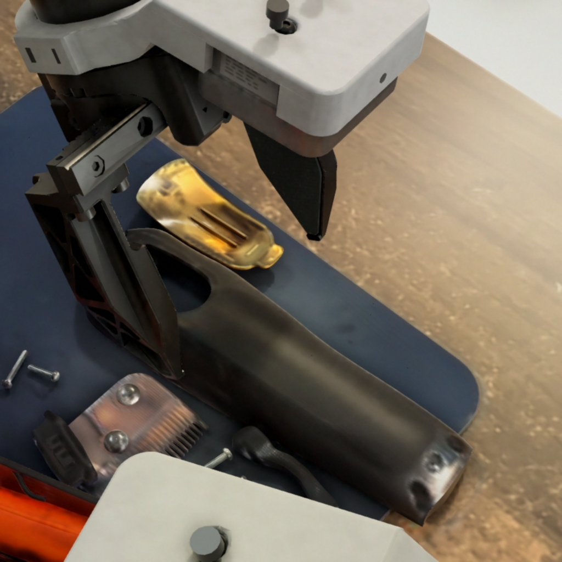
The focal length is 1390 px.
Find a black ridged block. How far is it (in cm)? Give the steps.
Position in the image: (63, 462)
Edges: (43, 422), (83, 482)
Apparent size = sqrt((83 - 43)**2 + (482 - 422)**2) = 72 px
Physical size ~ 2.5 cm
Depth = focal length * physical size / apparent size = 1390 * 2.5 / 72 = 48.3 cm
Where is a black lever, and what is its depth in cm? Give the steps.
Position in the image: (245, 440)
Edges: (236, 432), (330, 495)
Apparent size = sqrt((330 - 236)**2 + (495 - 432)**2) = 113 px
Physical size ~ 3.8 cm
Depth = focal length * physical size / apparent size = 1390 * 3.8 / 113 = 46.7 cm
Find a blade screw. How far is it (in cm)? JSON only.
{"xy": [114, 438], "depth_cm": 46.5}
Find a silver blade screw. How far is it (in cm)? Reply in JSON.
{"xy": [127, 395], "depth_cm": 47.4}
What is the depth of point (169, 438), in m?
0.47
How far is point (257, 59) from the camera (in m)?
0.34
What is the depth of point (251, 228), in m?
0.52
